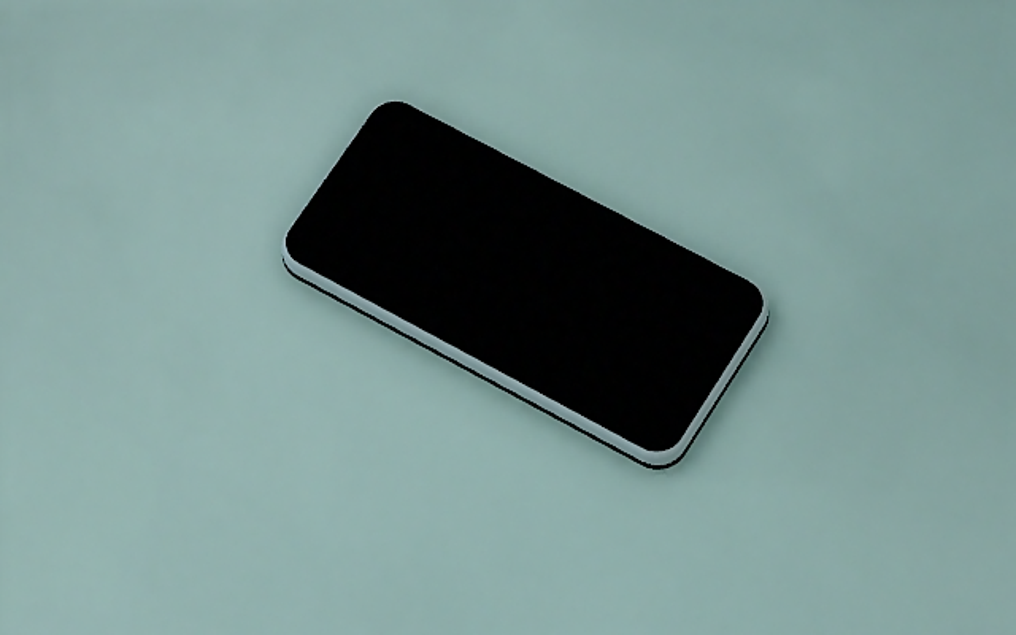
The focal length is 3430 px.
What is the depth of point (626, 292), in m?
1.11
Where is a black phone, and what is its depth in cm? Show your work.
Location: (591, 300)
Opposite edges: (327, 174), (726, 389)
Apparent size = sqrt((726 - 327)^2 + (389 - 174)^2) = 453 px
True size ≈ 15.3 cm
Distance from the camera = focal length * true size / apparent size = 3430 * 15.3 / 453 = 115.8 cm
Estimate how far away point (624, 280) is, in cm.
111.5
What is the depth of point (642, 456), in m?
1.09
